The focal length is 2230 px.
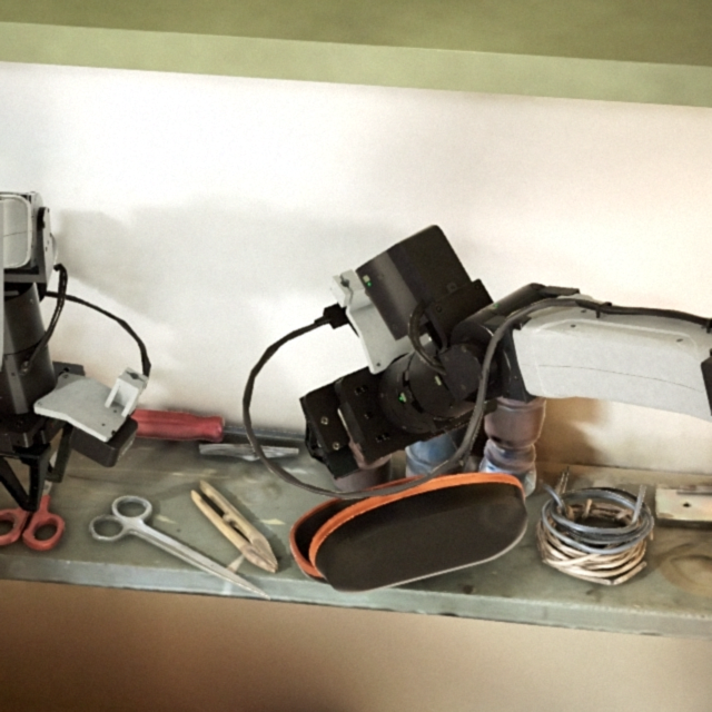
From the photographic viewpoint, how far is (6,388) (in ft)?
5.80

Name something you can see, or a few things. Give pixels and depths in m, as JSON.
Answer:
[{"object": "metal plate", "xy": [699, 513], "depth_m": 1.889}, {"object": "coiled beige cable", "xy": [546, 551], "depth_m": 1.842}, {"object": "red handled screwdriver", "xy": [157, 425], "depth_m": 1.958}, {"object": "red scissors", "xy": [31, 542], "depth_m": 1.856}]

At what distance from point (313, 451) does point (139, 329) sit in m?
0.29

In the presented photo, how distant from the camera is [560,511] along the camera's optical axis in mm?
1872

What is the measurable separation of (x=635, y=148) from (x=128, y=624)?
0.72 m

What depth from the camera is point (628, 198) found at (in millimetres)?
1783

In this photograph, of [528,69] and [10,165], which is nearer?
[528,69]

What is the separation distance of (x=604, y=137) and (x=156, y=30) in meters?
0.40

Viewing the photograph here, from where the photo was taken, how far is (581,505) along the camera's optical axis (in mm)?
1876

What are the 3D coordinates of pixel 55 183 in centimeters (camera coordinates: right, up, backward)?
(-25.0, 14.4, -184.7)

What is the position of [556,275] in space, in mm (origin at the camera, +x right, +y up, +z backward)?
(166, 67, -1836)

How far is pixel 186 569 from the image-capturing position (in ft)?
6.04

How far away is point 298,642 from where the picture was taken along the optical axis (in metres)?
2.12

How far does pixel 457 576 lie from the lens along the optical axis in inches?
72.20

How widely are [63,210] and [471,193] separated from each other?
1.128ft

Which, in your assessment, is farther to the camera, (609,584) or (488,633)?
(488,633)

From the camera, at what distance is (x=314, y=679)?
2.14m

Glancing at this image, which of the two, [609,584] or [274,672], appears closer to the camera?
[609,584]
